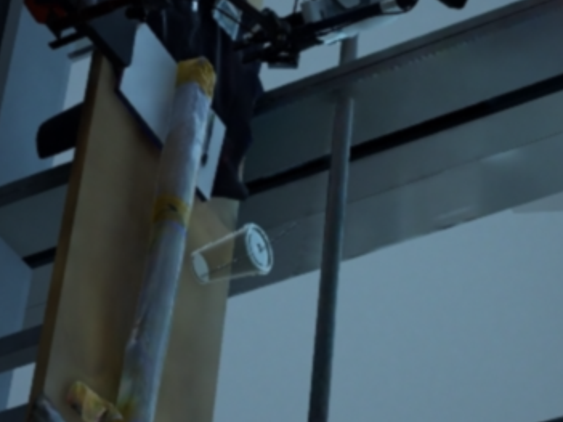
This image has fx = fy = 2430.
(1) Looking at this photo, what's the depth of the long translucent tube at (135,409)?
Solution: 13 ft.
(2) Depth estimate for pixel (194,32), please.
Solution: 15 ft.
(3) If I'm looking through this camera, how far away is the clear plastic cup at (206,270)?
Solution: 14 ft.
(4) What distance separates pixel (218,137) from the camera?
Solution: 15 ft.
